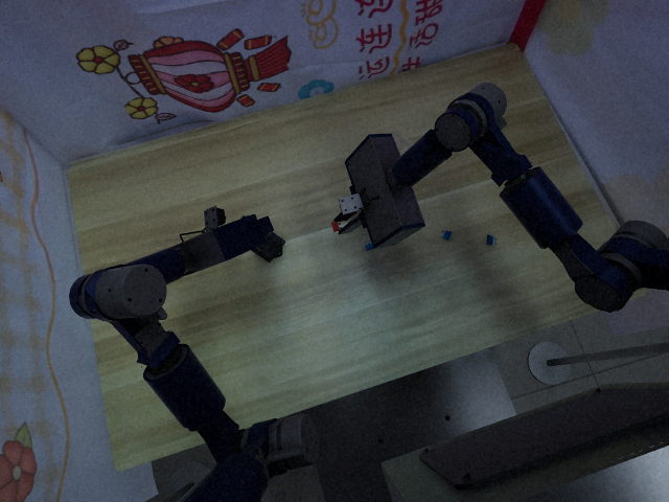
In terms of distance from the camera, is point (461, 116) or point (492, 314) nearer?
point (461, 116)

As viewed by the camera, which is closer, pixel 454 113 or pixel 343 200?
pixel 454 113

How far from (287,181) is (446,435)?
0.736 m

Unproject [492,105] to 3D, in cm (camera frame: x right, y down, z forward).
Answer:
(19.6, -18.0, 56.5)

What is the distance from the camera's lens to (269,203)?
906 millimetres

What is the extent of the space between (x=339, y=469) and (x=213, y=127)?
33.30 inches

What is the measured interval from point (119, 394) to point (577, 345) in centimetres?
142.6

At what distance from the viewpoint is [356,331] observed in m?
0.833

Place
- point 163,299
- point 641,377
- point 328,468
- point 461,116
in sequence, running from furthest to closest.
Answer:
point 641,377, point 328,468, point 461,116, point 163,299

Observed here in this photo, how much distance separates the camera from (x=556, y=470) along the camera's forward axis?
290 mm

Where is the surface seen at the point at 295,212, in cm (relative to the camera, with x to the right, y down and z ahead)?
(-7.7, -7.5, 90.0)

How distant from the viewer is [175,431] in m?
0.782

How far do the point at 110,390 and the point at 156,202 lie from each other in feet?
1.177

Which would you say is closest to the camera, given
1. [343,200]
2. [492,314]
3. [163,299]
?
[163,299]

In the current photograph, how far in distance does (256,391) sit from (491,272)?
48.5 centimetres

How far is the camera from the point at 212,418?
550mm

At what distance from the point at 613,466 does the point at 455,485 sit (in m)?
0.102

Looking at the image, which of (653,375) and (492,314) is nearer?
(492,314)

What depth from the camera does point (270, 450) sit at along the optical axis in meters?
0.573

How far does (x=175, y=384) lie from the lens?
51.7 cm

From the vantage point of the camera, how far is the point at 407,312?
84.3 centimetres

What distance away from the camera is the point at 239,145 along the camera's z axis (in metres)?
0.943

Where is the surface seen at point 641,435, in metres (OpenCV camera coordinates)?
(0.203, 0.122, 0.303)
